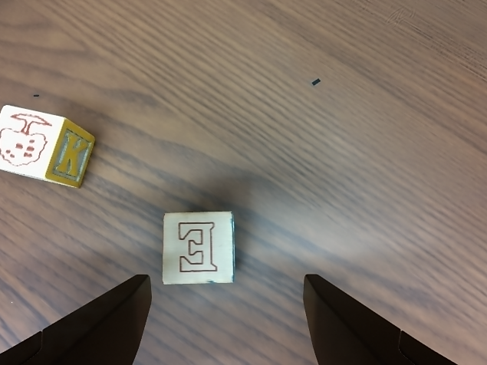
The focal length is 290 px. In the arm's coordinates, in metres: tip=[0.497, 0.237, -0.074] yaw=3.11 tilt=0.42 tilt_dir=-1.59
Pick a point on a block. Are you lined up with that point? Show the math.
Block: pixel (212, 236)
Going straight down, the gripper lands at: (229, 277)
Error right in the picture ~ -0.008 m
Error up in the picture ~ 0.018 m
Picture right, in the arm's axes = (cos(yaw), sin(yaw)) = (cos(3.11), sin(3.11)) = (-1.000, 0.032)
Picture up, in the arm's axes = (-sin(yaw), cos(yaw)) = (-0.032, -1.000)
Move = error right * picture right + error up * picture up = -0.008 * (-1.000, 0.032) + 0.018 * (-0.032, -1.000) = (0.007, -0.018) m
Goal = tip + move = (0.497, 0.237) + (0.007, -0.018) = (0.504, 0.219) m
Distance to move = sqrt(0.007**2 + (-0.018)**2) = 0.019 m
Lined up (within 0.02 m)? 0.019 < 0.02, so yes
